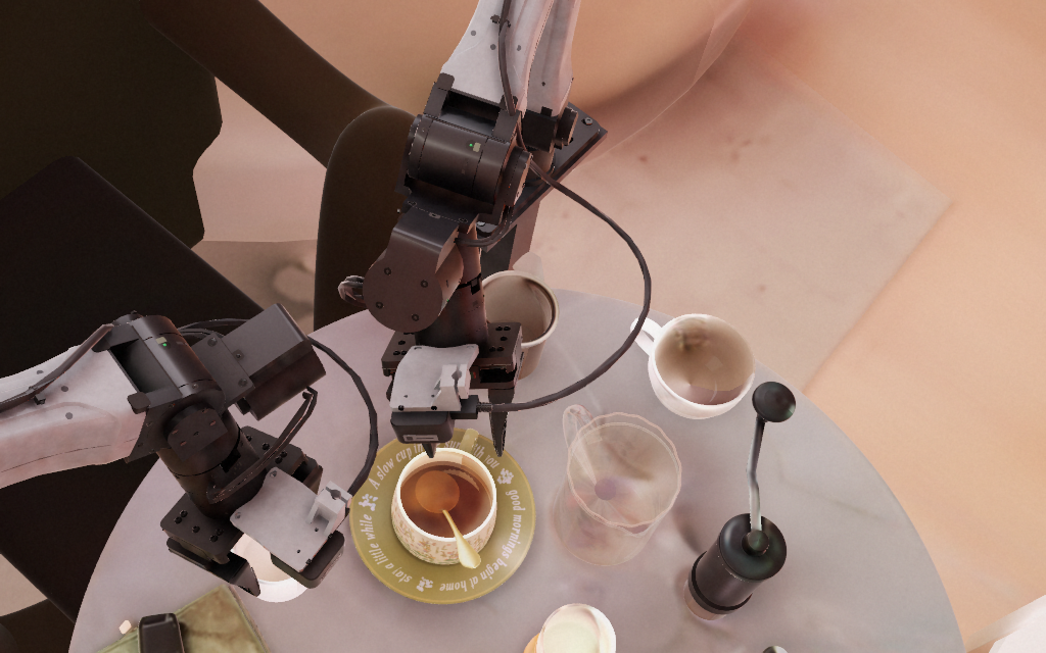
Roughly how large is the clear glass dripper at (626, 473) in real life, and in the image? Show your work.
Actual size ≈ 9.9 cm
Endpoints: (587, 423), (660, 515)
Size in the image = √((660 − 587)² + (515 − 423)²) = 117 px
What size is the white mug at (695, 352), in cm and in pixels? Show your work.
Actual size ≈ 10.4 cm
Endpoints: (682, 315), (719, 415)
Size in the image = √((719 − 682)² + (415 − 315)²) = 107 px
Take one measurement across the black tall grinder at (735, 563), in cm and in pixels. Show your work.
Actual size ≈ 5.0 cm
Endpoints: (714, 541), (758, 586)
Size in the image = √((758 − 714)² + (586 − 541)²) = 63 px
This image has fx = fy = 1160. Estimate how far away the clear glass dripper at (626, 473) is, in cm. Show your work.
Depth = focal length × actual size / size in the image = 1160 × 9.9 / 117 = 98.2 cm
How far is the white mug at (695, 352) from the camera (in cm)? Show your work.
Depth = focal length × actual size / size in the image = 1160 × 10.4 / 107 = 112.7 cm
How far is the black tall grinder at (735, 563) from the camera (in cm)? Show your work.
Depth = focal length × actual size / size in the image = 1160 × 5.0 / 63 = 92.1 cm
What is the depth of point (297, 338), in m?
0.797
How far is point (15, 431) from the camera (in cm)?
64.6
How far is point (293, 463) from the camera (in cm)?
87.5
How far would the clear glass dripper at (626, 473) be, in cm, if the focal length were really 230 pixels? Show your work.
Depth = focal length × actual size / size in the image = 230 × 9.9 / 117 = 19.5 cm
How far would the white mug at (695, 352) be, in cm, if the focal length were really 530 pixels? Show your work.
Depth = focal length × actual size / size in the image = 530 × 10.4 / 107 = 51.5 cm
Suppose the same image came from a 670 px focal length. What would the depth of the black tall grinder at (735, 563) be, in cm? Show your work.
Depth = focal length × actual size / size in the image = 670 × 5.0 / 63 = 53.2 cm
